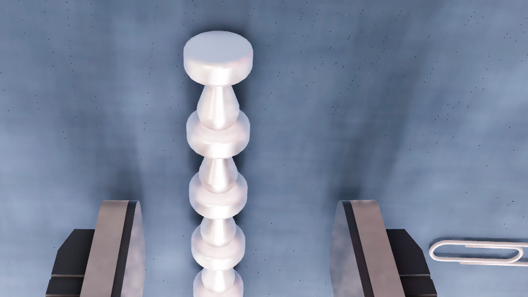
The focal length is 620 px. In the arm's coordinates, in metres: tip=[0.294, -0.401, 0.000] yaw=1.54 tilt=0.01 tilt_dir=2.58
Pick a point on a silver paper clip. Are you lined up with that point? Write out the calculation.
Silver paper clip: pixel (496, 261)
Going straight down, the gripper lands at: (237, 199)
Error right in the picture ≈ 0.061 m
Error up in the picture ≈ -0.019 m
Picture right, in the arm's axes = (cos(yaw), sin(yaw)) = (cos(1.54), sin(1.54)) = (0.031, 1.000)
Picture up, in the arm's axes = (-sin(yaw), cos(yaw)) = (-1.000, 0.031)
Move = error right × picture right + error up × picture up = 0.061 × (0.031, 1.000) + (-0.019) × (-1.000, 0.031) = (0.021, 0.060) m
Target = tip + move = (0.294, -0.401) + (0.021, 0.060) = (0.315, -0.341) m
Distance to move = √(0.021² + 0.060²) = 0.064 m
Lined up (within 0.02 m)? 0.064 ≥ 0.02, so no
